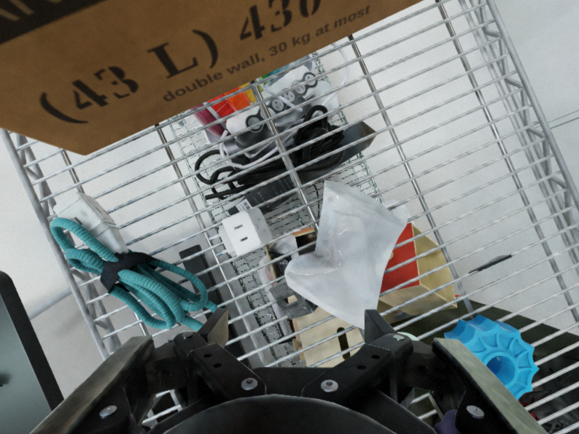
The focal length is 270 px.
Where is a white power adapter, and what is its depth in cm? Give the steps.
Position in the image: (252, 223)
Opposite edges: (230, 215), (246, 253)
Size in the image = sqrt((246 - 230)**2 + (253 - 215)**2) = 41 px
True size ~ 3.8 cm
Distance = focal length * true size / size in the image = 270 * 3.8 / 41 = 25.0 cm
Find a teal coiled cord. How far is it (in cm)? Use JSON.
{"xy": [106, 236], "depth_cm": 24.8}
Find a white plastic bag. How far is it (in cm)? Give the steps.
Position in the image: (343, 277)
Opposite edges: (323, 308), (368, 195)
Size in the image = sqrt((368 - 323)**2 + (308 - 195)**2) = 122 px
True size ~ 12.0 cm
Distance = focal length * true size / size in the image = 270 * 12.0 / 122 = 26.6 cm
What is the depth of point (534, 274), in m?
1.006
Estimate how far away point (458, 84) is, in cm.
99.6
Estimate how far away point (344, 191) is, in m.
0.272
